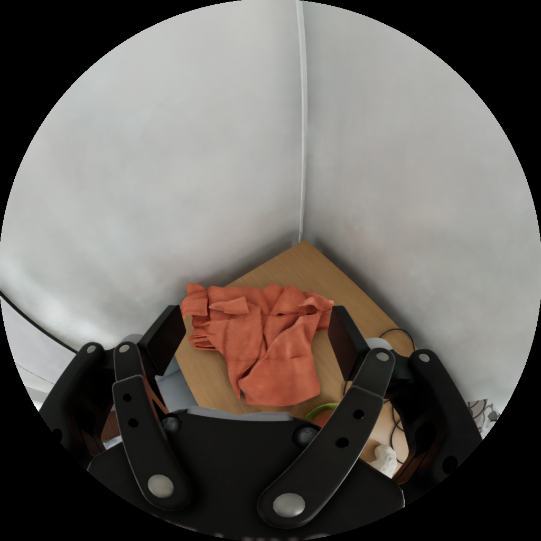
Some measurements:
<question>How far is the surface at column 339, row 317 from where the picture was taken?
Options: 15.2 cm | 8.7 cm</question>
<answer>8.7 cm</answer>
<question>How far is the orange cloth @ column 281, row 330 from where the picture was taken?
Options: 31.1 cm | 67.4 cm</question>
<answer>31.1 cm</answer>
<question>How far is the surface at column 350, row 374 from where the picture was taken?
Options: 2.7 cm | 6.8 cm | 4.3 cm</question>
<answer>6.8 cm</answer>
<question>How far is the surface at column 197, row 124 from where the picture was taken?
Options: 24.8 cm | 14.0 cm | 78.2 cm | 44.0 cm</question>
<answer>24.8 cm</answer>
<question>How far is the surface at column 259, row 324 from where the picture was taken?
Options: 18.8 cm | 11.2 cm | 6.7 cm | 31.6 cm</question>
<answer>31.6 cm</answer>
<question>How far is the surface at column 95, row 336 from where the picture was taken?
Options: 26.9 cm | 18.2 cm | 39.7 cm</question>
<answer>39.7 cm</answer>
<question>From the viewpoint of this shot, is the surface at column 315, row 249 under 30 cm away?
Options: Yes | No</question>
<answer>No</answer>
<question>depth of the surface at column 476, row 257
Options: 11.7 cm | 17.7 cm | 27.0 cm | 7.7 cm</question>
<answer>17.7 cm</answer>
